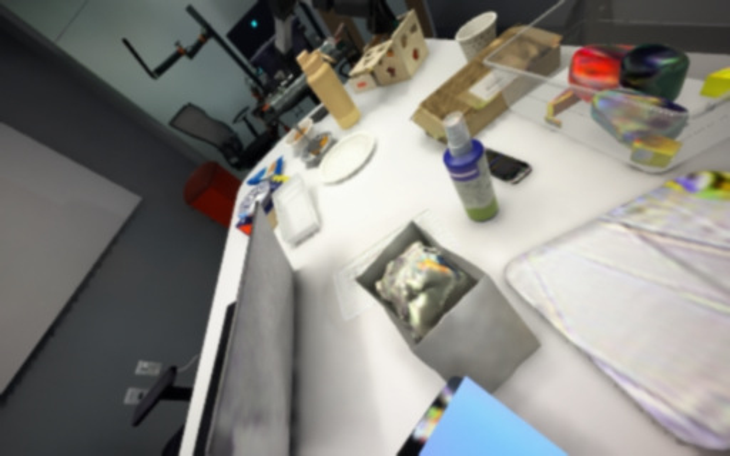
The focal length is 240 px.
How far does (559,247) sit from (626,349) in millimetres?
122

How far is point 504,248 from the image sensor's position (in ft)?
1.178

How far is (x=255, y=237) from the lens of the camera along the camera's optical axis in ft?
1.284

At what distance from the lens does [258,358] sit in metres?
0.323

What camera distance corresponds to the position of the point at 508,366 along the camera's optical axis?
0.901 feet

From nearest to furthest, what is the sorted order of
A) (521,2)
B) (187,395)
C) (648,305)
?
(648,305) < (187,395) < (521,2)

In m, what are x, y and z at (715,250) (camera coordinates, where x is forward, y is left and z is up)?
(0.239, -0.350, -0.022)

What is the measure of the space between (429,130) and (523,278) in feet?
1.167

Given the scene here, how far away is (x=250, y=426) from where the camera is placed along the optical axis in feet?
0.885

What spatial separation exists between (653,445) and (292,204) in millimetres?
748

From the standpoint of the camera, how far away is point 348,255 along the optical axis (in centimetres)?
52.9

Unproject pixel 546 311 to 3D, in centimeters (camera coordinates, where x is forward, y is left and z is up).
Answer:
(28.4, -21.6, -9.9)

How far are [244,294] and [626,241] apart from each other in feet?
1.544

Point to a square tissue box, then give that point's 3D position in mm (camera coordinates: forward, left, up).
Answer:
(461, 321), at (232, -93, -91)

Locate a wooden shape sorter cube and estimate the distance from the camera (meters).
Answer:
[411,40], 0.785 meters

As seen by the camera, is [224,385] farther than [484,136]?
No

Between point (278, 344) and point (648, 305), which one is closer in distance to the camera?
point (648, 305)

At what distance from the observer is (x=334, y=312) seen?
1.528 feet

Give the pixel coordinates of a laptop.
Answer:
(243,356)

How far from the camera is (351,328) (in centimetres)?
42.7

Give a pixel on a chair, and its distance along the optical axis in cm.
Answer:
(273,144), 240.2 cm

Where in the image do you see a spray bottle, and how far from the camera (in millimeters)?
[461,156], 309 millimeters
